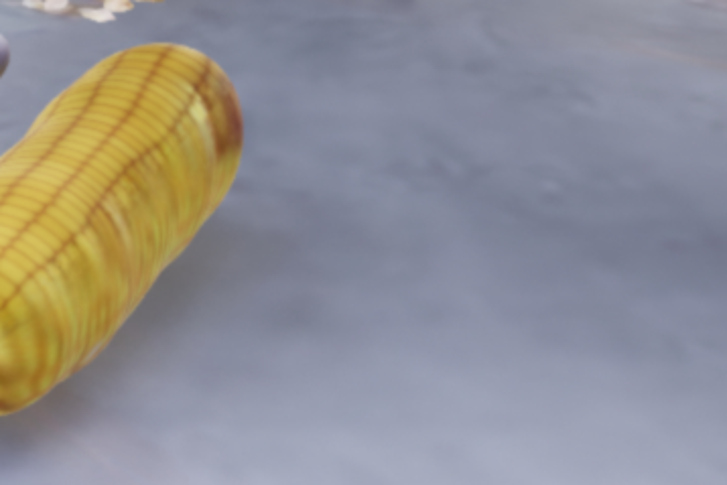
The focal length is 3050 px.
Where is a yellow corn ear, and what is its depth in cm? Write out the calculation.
Location: (68, 185)
Edges: (0, 156), (141, 298)
Span in the image = sqrt((141 - 0)^2 + (298 - 156)^2) = 200 px
Actual span: about 4.8 cm
Depth = focal length * actual span / span in the image = 3050 * 4.8 / 200 = 73.2 cm
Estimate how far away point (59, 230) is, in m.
0.705
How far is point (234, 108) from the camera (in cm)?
79.0
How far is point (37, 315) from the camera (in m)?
0.687
